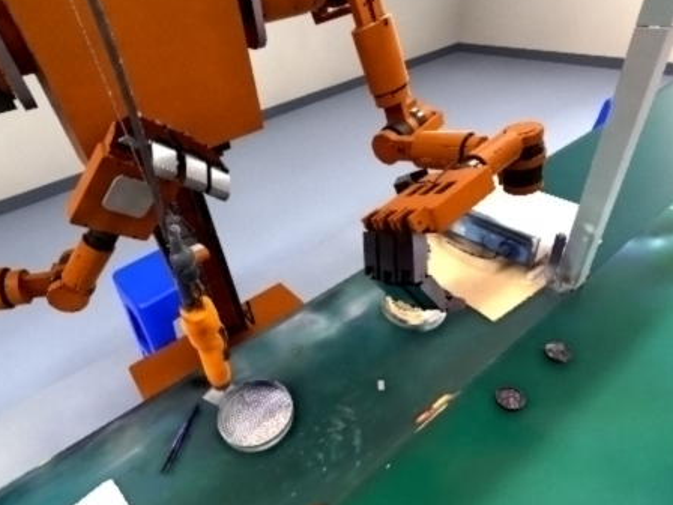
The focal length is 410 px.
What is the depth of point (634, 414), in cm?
56.3
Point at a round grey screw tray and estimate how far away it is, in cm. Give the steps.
Location: (254, 393)
Edges: (227, 443), (283, 387)
Span in the image = sqrt((283 - 227)**2 + (443 - 387)**2) = 79 px
Real span ~ 11.7 cm
Distance from the camera = focal length * real span / span in the image = 410 * 11.7 / 79 = 60.7 cm
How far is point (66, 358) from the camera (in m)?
1.809
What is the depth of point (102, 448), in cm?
61.6
